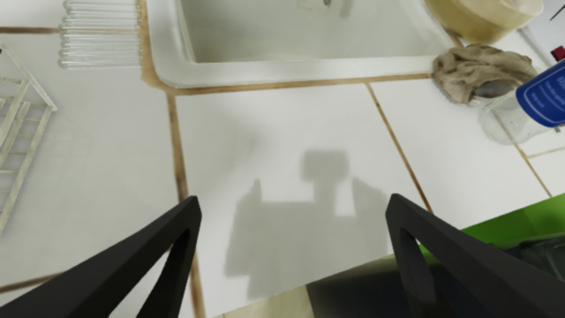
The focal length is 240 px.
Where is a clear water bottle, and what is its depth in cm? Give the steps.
Pixel: (524, 102)
Edges: (519, 86), (546, 132)
Apparent size = sqrt((546 - 519)^2 + (132 - 86)^2) = 53 px
Physical size ≈ 6.5 cm
Distance from the camera = focal length * physical size / apparent size = 240 * 6.5 / 53 = 29.4 cm
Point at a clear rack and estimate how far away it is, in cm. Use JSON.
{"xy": [9, 120], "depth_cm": 17.6}
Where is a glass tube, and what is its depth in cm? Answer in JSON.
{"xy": [104, 26], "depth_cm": 26.3}
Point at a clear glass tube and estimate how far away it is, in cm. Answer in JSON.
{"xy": [97, 60], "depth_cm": 24.4}
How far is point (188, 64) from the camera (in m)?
0.277
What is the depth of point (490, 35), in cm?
42.0
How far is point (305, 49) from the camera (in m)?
0.657
